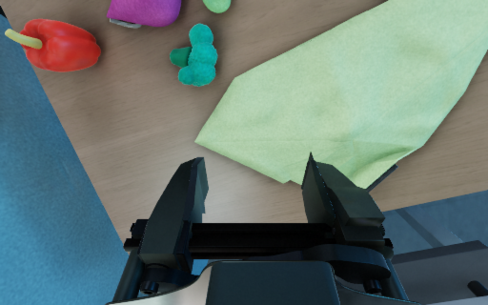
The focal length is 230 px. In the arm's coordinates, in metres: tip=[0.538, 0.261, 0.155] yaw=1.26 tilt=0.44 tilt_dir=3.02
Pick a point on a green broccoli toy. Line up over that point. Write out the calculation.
Green broccoli toy: at (194, 64)
Spot straight below the gripper: (260, 128)
Gap right in the picture ~ -0.064 m
Gap up in the picture ~ 0.065 m
Picture right, in the arm's axes = (cos(yaw), sin(yaw)) = (cos(1.26), sin(1.26)) = (0.306, 0.952)
Picture up, in the arm's axes = (-sin(yaw), cos(yaw)) = (-0.952, 0.306)
Move = gap right * picture right + gap up * picture up = -0.064 * (0.306, 0.952) + 0.065 * (-0.952, 0.306) = (-0.081, -0.041) m
Goal = tip + move = (0.538, 0.261) + (-0.081, -0.041) = (0.457, 0.220) m
Length of the move = sqrt((-0.081)**2 + (-0.041)**2) = 0.091 m
Already lined up (within 0.02 m)? 0.091 >= 0.02, so no
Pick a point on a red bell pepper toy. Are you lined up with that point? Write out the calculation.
Red bell pepper toy: at (50, 40)
Spot straight below the gripper: (260, 128)
Gap right in the picture ~ -0.190 m
Gap up in the picture ~ 0.084 m
Picture right, in the arm's axes = (cos(yaw), sin(yaw)) = (cos(1.26), sin(1.26)) = (0.306, 0.952)
Picture up, in the arm's axes = (-sin(yaw), cos(yaw)) = (-0.952, 0.306)
Move = gap right * picture right + gap up * picture up = -0.190 * (0.306, 0.952) + 0.084 * (-0.952, 0.306) = (-0.138, -0.155) m
Goal = tip + move = (0.538, 0.261) + (-0.138, -0.155) = (0.400, 0.106) m
Length of the move = sqrt((-0.138)**2 + (-0.155)**2) = 0.208 m
Lined up (within 0.02 m)? 0.208 >= 0.02, so no
